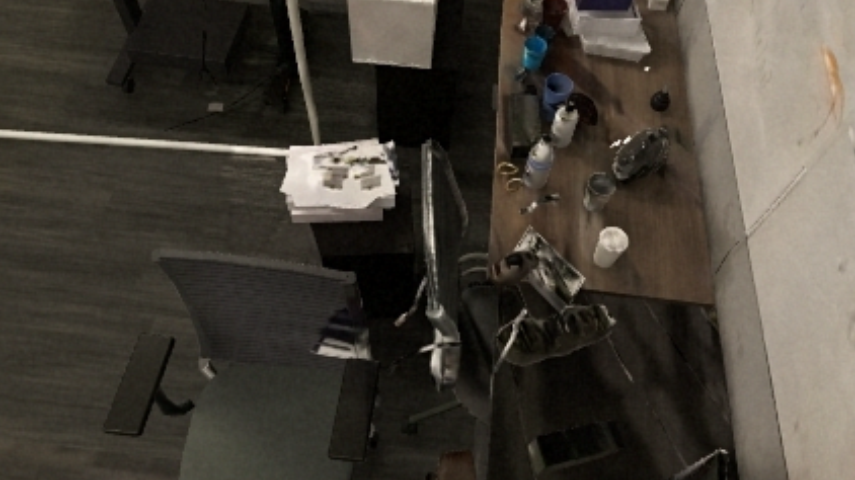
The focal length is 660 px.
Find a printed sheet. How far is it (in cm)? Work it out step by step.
Position in the image: (353, 173)
Edges: (283, 182), (388, 171)
Size in pixels = √((388 - 283)² + (182 - 171)²) = 106 px
Physical size ≈ 31.4 cm
Depth = focal length × physical size / size in pixels = 660 × 31.4 / 106 = 195.5 cm
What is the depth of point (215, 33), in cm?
295.6
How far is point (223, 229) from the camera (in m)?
2.63
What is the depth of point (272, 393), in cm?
183.0
